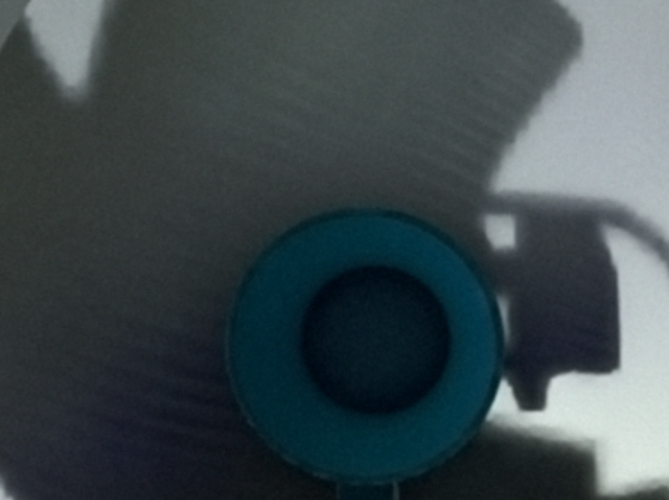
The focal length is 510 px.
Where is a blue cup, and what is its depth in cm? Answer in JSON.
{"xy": [325, 366], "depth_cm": 13.9}
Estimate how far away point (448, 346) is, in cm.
14.0
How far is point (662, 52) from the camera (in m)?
0.160
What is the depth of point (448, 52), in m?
0.159
